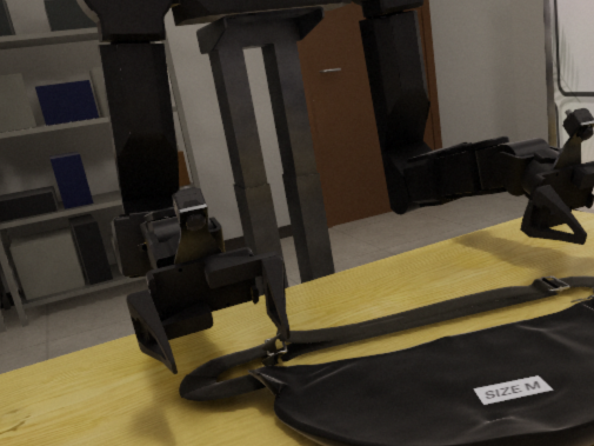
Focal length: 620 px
Query: Distance of the black bag strap at 505,297 from camera < 40 inches?
1) No
2) Yes
Result: 2)
Query: Compute the depth of the surface at 229,400 in camera coordinates.
1) 24 inches
2) 8 inches
3) 14 inches
4) 41 inches
Result: 1)
Query: Need to know how much deeper the surface at 424,124 is than the black cross body bag at 444,385.
1) 12 inches
2) 23 inches
Result: 2)
Query: At what distance from the camera does the surface at 424,325 appear?
1) 17 inches
2) 27 inches
Result: 2)
Query: The surface at 487,308 is how far from the camera?
1) 226 inches
2) 27 inches
3) 112 inches
4) 55 inches
Result: 2)
Query: Camera distance of the surface at 465,160?
1) 36 inches
2) 18 inches
Result: 1)
